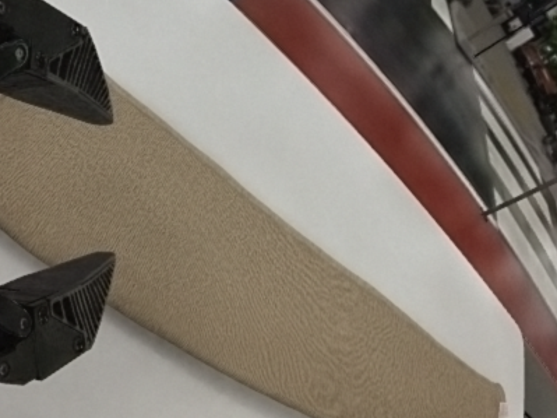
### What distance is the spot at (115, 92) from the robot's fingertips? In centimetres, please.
roughly 17.5 cm

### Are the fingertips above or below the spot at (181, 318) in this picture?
above

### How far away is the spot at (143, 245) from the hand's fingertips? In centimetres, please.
roughly 11.9 cm

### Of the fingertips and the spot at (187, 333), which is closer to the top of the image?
the fingertips

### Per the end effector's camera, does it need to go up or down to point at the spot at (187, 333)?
down

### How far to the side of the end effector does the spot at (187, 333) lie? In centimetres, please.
1.0 cm right

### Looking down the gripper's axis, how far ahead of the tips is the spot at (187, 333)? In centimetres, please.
roughly 9.9 cm

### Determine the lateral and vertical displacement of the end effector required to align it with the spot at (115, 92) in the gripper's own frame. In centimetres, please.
6.5 cm left, then 7.8 cm up

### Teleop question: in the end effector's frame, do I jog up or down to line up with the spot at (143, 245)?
down

